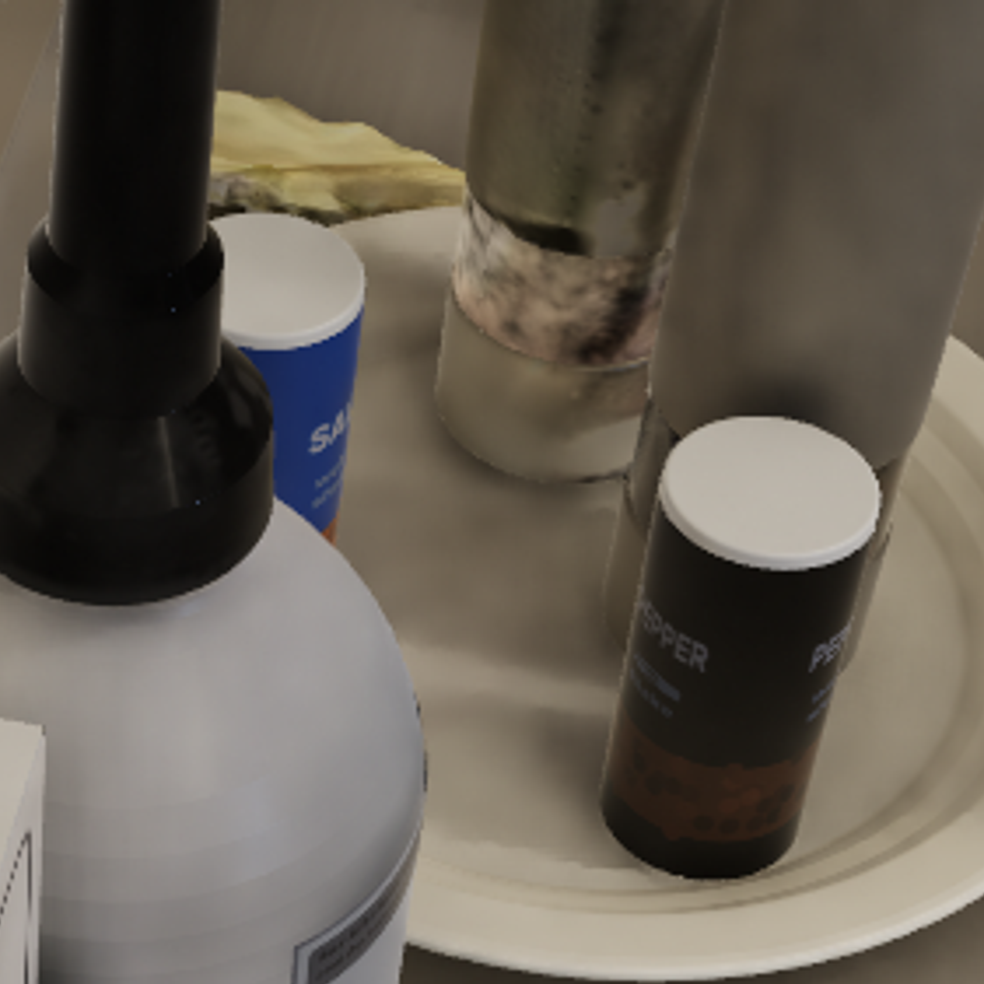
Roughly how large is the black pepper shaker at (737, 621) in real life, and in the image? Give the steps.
Actual size ≈ 9.3 cm
Opposite edges: (675, 874), (788, 420)
Apparent size = sqrt((788 - 675)^2 + (874 - 420)^2) = 468 px
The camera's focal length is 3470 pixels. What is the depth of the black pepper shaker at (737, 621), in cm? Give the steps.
Depth = focal length * actual size / apparent size = 3470 * 9.3 / 468 = 69.0 cm
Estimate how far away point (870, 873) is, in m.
0.66
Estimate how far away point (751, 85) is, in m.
0.61
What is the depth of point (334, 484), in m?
0.69
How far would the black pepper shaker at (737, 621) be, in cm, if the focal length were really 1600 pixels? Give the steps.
Depth = focal length * actual size / apparent size = 1600 * 9.3 / 468 = 31.8 cm
